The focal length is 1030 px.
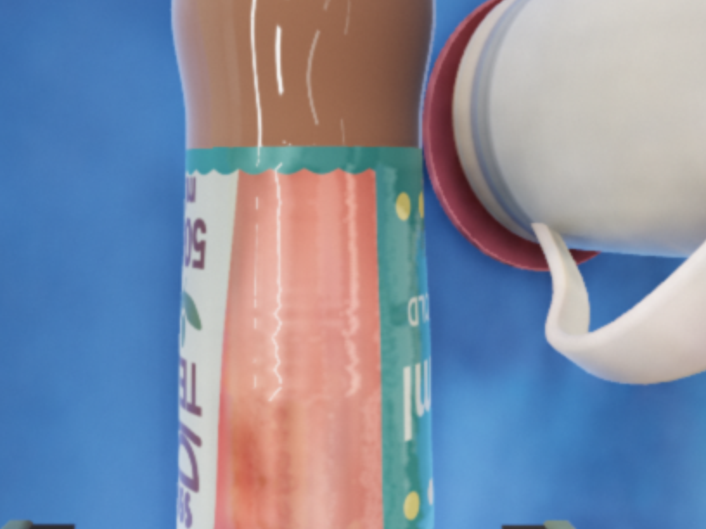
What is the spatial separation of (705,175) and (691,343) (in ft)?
0.12

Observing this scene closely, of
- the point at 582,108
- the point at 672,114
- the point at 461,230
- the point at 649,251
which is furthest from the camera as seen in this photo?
the point at 461,230

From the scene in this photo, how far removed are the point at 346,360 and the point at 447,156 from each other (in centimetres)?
9.9

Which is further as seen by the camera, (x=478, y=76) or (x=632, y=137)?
(x=478, y=76)

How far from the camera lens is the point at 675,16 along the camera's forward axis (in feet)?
0.75

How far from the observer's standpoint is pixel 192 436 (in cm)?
24.3

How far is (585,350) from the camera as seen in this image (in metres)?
0.23

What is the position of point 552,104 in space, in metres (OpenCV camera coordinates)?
(0.050, -0.040, 0.260)

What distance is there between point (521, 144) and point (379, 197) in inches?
2.32

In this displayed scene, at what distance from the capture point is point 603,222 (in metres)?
0.27

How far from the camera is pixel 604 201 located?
25.7 cm

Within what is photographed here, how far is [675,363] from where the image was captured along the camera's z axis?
228mm

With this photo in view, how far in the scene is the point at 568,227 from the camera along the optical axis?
282 millimetres

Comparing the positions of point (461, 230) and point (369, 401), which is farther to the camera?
point (461, 230)

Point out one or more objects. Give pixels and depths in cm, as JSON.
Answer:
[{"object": "white mug", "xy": [642, 128], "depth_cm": 23.5}, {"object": "clear plastic bottle", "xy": [269, 299], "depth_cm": 22.9}]

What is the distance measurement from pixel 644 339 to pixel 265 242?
0.276ft

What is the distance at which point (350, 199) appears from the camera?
0.753ft

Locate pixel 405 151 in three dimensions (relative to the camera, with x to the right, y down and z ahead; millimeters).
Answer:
(12, -26, 240)
